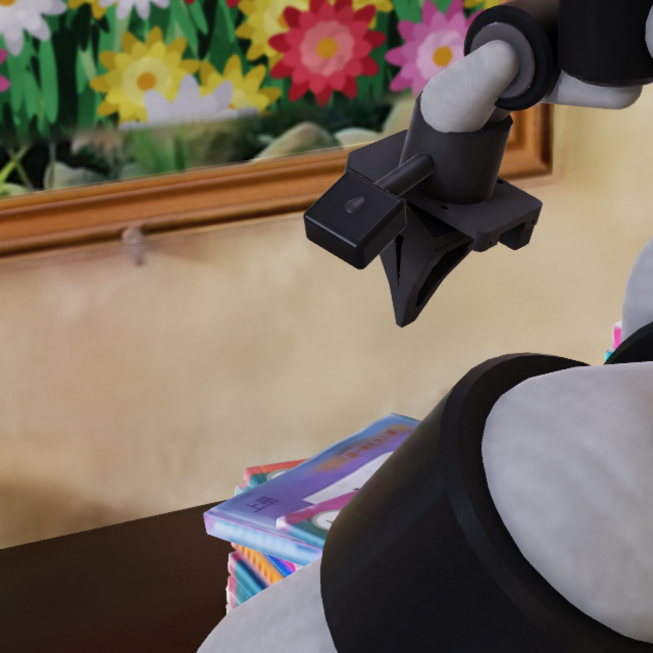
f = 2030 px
Looking through the camera, the surface at (409, 521) is about forty-seven centimetres away.
From the viewpoint of this photo, the surface at (304, 445) is one hundred seventy-six centimetres away.
The camera's distance to the surface at (358, 10) comes out to one hundred sixty-four centimetres.
Measured from the camera, the closer of the surface at (616, 316) and the surface at (137, 639) is the surface at (137, 639).
